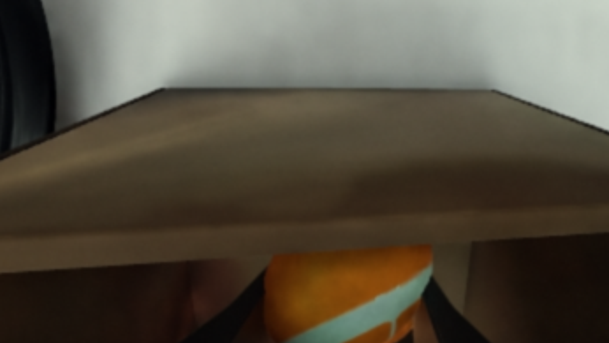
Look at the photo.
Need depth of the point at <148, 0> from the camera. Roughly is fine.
14 cm
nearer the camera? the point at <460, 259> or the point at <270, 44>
The point at <270, 44>
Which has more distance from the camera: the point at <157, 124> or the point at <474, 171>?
The point at <157, 124>
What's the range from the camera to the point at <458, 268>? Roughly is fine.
19 cm
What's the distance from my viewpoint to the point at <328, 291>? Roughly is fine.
8 cm
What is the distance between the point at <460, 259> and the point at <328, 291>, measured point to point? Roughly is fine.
13 cm
